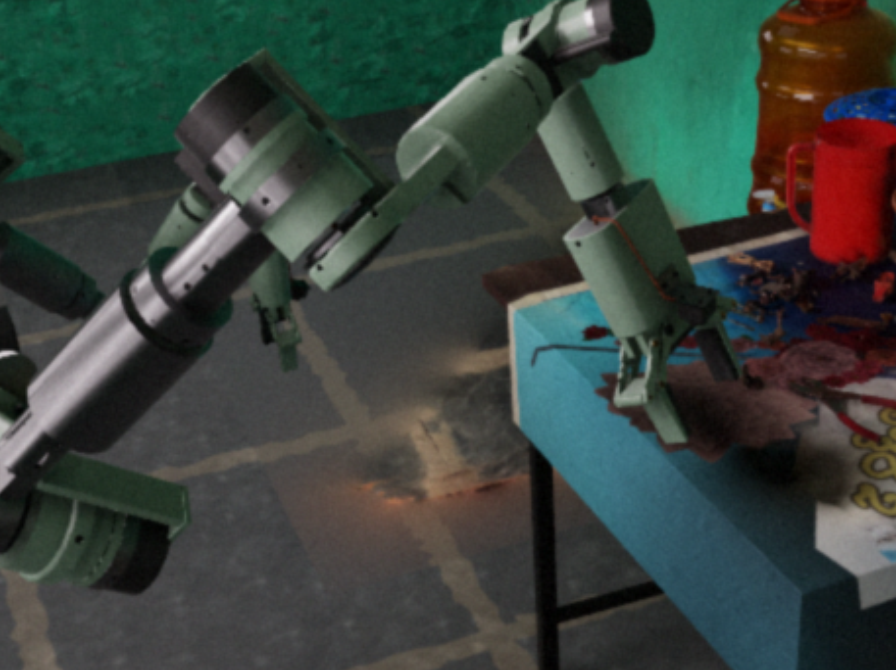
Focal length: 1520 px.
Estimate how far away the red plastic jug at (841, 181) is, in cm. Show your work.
Physical size ≈ 21.9 cm
Edge pixels: (831, 264), (849, 117)
Size in pixels = sqrt((849 - 831)^2 + (264 - 117)^2) = 148 px
Distance from the camera = focal length * physical size / size in pixels = 1520 * 21.9 / 148 = 224.9 cm
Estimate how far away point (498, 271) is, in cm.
229.8
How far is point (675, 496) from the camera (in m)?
1.821
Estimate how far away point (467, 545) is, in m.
3.024
